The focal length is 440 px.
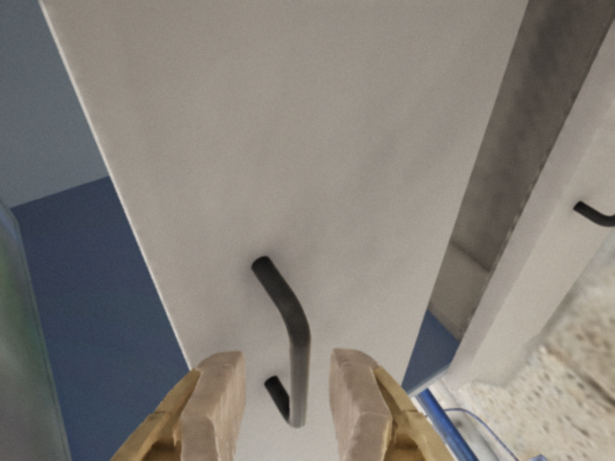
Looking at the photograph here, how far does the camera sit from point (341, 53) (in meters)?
0.117

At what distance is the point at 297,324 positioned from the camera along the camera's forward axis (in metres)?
0.140

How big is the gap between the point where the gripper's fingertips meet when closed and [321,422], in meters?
0.150

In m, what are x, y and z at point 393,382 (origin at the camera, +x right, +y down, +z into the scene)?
(0.027, 0.048, 0.137)

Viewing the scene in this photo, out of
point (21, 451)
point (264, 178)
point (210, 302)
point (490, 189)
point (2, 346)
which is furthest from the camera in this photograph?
point (490, 189)

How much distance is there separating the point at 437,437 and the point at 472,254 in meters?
0.466

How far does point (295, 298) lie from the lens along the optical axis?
14.3 centimetres

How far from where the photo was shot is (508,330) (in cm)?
43.4

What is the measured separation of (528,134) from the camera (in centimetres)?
41.2

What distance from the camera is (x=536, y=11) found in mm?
361

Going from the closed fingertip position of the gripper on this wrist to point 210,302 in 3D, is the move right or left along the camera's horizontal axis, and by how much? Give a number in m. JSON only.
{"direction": "left", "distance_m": 0.026}

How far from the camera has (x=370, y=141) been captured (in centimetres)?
14.6

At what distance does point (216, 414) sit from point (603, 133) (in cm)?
25.6

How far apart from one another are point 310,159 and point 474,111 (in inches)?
2.92

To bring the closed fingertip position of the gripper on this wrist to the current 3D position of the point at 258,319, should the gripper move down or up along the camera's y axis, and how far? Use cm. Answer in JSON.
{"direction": "up", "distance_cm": 2.2}

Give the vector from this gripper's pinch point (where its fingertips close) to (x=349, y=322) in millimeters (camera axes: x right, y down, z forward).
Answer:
(29, -11, 56)

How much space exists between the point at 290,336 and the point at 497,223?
0.410 meters

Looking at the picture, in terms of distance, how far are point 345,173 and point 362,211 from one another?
0.97 inches

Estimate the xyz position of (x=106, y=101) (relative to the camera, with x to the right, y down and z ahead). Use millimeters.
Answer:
(-42, -27, 92)

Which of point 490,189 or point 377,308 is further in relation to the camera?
point 490,189

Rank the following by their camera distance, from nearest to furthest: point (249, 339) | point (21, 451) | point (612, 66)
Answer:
point (249, 339), point (612, 66), point (21, 451)

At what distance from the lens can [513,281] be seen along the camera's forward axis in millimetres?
342

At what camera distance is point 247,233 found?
0.464 ft

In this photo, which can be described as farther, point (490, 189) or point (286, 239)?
point (490, 189)

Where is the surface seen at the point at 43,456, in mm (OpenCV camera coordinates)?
(-205, 176, 341)

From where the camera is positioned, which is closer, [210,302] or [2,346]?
[210,302]

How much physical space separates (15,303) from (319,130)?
445mm
